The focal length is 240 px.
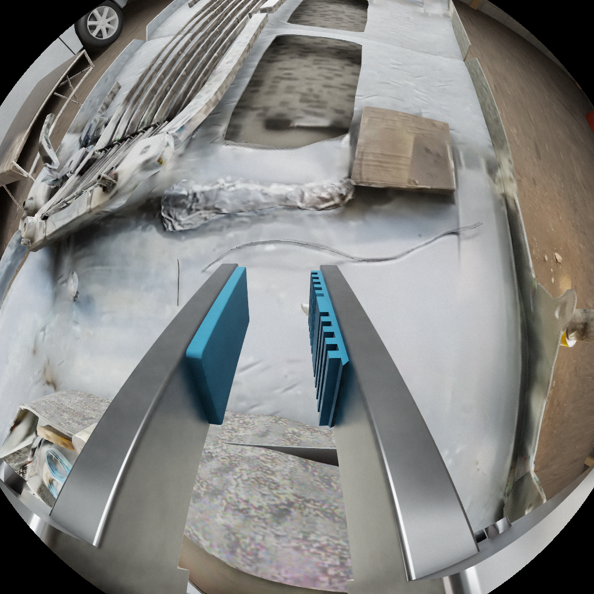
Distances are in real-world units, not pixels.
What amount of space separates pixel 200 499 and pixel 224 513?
1.7 centimetres

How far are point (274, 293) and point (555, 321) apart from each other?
0.253m

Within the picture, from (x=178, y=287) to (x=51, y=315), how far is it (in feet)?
0.717

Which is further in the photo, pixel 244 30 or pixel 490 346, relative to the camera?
pixel 244 30

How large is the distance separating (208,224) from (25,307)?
325 millimetres

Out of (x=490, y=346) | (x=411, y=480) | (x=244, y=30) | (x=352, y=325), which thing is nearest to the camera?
(x=411, y=480)

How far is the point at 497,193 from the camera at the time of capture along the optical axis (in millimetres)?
194

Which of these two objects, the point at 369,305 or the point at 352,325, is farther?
the point at 369,305

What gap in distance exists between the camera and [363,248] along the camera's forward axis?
0.230 metres

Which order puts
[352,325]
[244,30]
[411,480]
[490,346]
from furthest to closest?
[244,30] > [490,346] > [352,325] > [411,480]

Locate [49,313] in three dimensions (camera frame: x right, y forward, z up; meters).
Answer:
(-0.341, 0.209, -0.023)

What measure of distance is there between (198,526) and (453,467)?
0.202m

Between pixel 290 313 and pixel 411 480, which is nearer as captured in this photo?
pixel 411 480

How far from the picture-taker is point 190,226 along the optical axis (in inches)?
8.86

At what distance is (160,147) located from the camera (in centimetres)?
15.0

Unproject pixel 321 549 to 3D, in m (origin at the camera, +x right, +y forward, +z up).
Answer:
(0.011, 0.068, -0.116)

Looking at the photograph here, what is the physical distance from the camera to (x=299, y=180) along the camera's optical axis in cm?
23.3

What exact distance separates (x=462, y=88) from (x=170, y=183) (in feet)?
1.402

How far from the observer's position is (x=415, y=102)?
22.6cm

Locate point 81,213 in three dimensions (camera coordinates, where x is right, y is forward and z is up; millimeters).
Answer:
(-204, 156, 79)

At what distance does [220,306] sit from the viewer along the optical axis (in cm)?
5.3

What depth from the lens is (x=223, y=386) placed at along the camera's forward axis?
0.166 feet

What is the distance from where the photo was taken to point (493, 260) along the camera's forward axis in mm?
195
